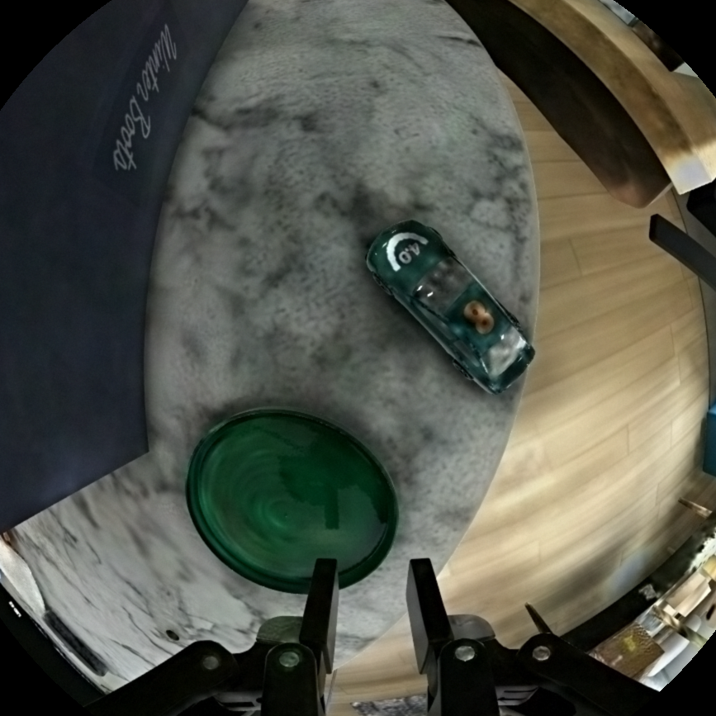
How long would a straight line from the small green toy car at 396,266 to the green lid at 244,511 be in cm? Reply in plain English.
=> About 11.3 centimetres.
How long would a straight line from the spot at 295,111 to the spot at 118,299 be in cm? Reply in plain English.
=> About 11.1 centimetres.
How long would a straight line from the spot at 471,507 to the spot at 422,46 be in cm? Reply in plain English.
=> About 23.6 centimetres.
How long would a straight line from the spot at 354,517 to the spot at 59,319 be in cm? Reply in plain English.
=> About 12.7 centimetres.
